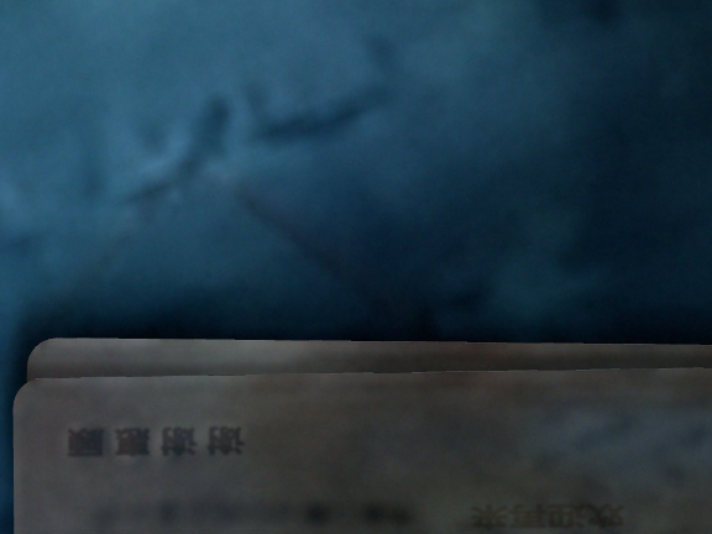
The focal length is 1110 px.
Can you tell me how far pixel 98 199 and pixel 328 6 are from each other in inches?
1.34

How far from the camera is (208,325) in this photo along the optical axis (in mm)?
127

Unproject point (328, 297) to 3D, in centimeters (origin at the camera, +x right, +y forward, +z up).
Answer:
(-0.3, 12.6, -0.3)

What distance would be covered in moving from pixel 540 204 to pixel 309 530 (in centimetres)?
4.4

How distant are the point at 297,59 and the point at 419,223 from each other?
0.023 meters

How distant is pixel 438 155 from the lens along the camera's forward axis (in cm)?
12.5

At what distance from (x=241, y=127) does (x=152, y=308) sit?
0.023m

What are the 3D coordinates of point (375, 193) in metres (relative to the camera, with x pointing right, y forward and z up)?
(0.002, 0.125, 0.008)

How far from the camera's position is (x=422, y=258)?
0.411 ft

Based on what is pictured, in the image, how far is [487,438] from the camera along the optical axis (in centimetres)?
11.9

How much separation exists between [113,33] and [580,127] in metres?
0.054

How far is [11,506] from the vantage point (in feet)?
0.422

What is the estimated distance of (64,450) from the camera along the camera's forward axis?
0.121 meters

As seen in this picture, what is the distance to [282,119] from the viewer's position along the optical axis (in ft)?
0.414

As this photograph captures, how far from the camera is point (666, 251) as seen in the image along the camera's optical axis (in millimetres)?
123

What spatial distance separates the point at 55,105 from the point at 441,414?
0.184 ft

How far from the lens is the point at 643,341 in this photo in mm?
124

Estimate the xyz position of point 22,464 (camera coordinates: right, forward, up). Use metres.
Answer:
(-0.036, 0.121, -0.021)
